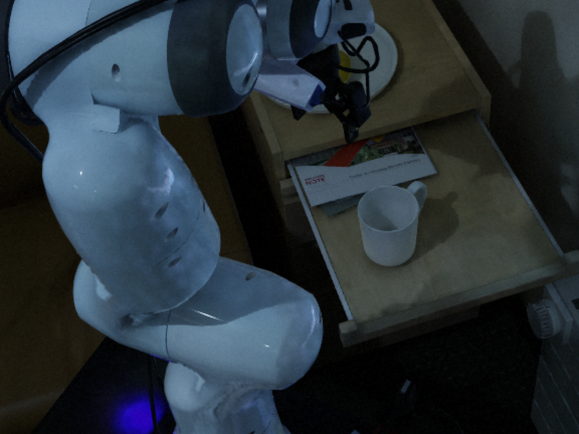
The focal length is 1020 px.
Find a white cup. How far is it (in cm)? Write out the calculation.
Location: (379, 214)
Endpoints: (390, 185), (401, 262)
Apparent size = √((401 - 390)² + (262 - 185)²) = 78 px
Physical size ≈ 11.8 cm
Depth = focal length × physical size / apparent size = 1020 × 11.8 / 78 = 154.3 cm
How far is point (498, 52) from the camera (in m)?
1.994
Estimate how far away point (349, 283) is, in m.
1.552
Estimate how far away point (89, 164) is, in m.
0.737
